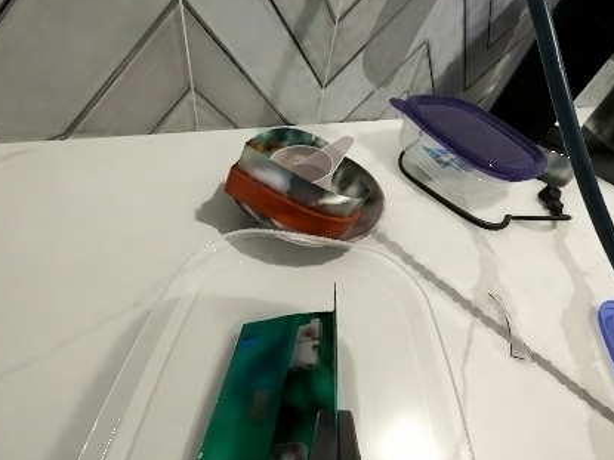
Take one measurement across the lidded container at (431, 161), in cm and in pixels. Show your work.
Actual size ≈ 13.6 cm
Edge pixels: (399, 136), (496, 193)
Size in pixels = √((496 − 399)² + (193 − 136)²) = 113 px
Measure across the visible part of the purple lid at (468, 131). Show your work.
Actual size ≈ 17.1 cm
Edge pixels: (412, 94), (536, 177)
Size in pixels = √((536 − 412)² + (177 − 94)²) = 149 px
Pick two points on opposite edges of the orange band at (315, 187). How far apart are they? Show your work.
Actual size ≈ 9.3 cm
Edge pixels: (242, 151), (359, 209)
Size in pixels = √((359 − 242)² + (209 − 151)²) = 131 px
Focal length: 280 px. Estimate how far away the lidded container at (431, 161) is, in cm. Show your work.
Distance from the camera = focal length × actual size ÷ size in pixels = 280 × 13.6 ÷ 113 = 33.7 cm
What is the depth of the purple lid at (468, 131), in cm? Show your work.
Distance from the camera = focal length × actual size ÷ size in pixels = 280 × 17.1 ÷ 149 = 32.1 cm
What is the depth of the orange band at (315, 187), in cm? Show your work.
Distance from the camera = focal length × actual size ÷ size in pixels = 280 × 9.3 ÷ 131 = 19.9 cm
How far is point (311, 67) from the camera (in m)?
0.309
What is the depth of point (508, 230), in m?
0.314
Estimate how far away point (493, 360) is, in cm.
19.9
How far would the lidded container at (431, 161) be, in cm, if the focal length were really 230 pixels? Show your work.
Distance from the camera = focal length × actual size ÷ size in pixels = 230 × 13.6 ÷ 113 = 27.7 cm
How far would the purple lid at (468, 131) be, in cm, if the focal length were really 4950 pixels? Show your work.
Distance from the camera = focal length × actual size ÷ size in pixels = 4950 × 17.1 ÷ 149 = 568.1 cm
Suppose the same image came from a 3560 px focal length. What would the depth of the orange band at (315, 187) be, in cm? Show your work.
Distance from the camera = focal length × actual size ÷ size in pixels = 3560 × 9.3 ÷ 131 = 252.7 cm
